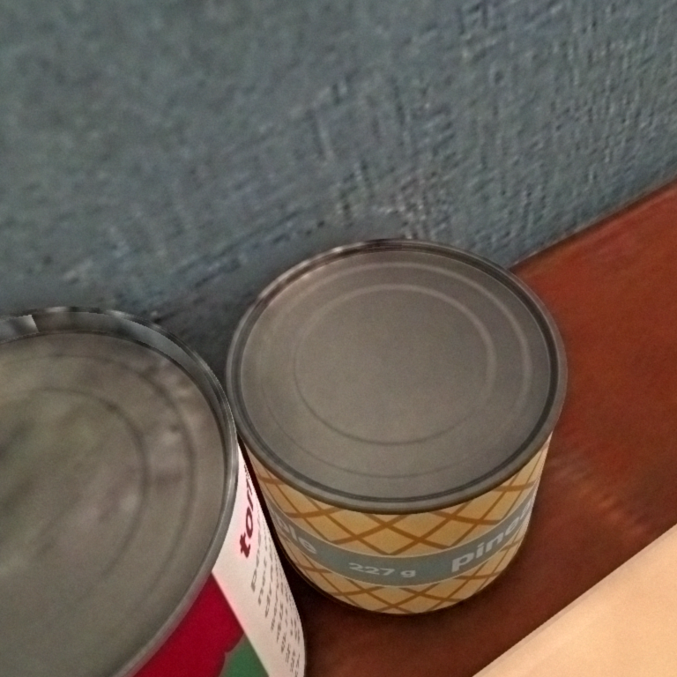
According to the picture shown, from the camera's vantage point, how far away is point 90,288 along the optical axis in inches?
5.54

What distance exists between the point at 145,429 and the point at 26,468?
0.02 metres

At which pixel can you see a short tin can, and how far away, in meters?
[359, 373], 0.135 meters

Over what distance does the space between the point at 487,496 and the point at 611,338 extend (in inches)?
3.85

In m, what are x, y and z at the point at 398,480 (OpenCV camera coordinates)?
(0.010, 0.024, 0.119)

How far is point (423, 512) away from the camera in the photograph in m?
0.12

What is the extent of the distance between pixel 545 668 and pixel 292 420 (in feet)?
0.26

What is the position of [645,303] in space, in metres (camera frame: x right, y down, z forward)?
(0.089, -0.010, 0.205)

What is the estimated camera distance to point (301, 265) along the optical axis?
15.2 cm

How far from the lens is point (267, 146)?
0.14 meters

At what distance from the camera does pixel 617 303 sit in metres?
0.21

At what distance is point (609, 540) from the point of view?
0.532 ft

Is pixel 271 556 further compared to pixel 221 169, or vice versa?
pixel 221 169

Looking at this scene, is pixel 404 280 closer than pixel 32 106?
No

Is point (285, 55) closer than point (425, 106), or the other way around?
point (285, 55)

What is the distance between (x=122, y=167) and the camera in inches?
5.01

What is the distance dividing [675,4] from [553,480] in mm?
129

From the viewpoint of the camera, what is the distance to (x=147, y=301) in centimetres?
15.1
